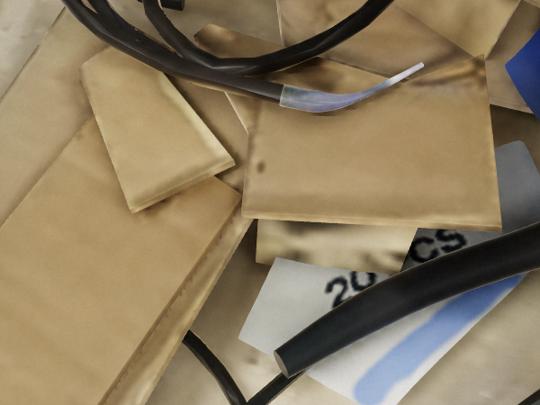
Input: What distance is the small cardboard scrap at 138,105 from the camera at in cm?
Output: 27.1 cm
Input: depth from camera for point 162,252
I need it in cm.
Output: 24.4 cm
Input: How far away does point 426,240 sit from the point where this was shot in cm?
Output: 27.3 cm
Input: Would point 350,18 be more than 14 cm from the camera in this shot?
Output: Yes
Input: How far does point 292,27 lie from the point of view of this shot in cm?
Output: 28.2 cm
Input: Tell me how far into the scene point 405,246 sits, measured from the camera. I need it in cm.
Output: 24.9 cm
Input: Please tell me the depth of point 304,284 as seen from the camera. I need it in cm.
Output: 27.0 cm
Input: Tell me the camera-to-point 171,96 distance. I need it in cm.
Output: 27.1 cm
